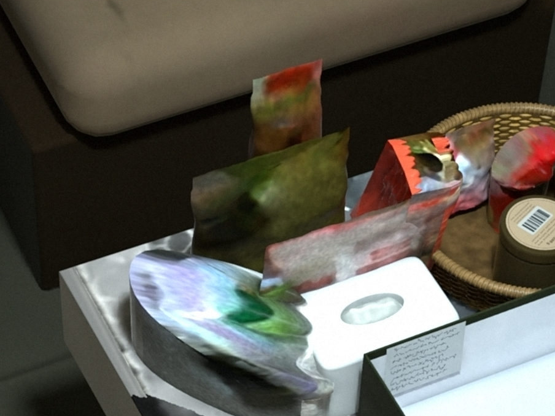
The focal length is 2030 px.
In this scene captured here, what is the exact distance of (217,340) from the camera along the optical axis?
85.93 inches

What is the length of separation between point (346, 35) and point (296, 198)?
21.18 inches

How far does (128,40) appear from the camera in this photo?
8.658ft

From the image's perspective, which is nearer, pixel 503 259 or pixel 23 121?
pixel 503 259

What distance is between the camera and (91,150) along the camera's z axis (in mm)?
2751

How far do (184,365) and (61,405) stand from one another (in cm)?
59.7

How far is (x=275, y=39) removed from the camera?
2.701 meters

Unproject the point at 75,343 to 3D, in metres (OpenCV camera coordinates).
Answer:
(-0.242, 0.162, 2.424)

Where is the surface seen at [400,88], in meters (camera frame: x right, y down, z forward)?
(0.179, -0.173, 2.950)

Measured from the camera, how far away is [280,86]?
2.273 metres

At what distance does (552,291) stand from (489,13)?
0.726 m

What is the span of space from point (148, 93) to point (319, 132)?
400mm

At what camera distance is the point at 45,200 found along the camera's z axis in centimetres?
277.9

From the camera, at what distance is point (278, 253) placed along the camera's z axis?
2162mm

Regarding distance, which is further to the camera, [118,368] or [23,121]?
[23,121]

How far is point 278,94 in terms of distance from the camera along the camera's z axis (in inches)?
89.67

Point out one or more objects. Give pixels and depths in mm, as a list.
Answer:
- pastel pouch [226,362]: 2184 mm
- snack bag [320,265]: 2211 mm
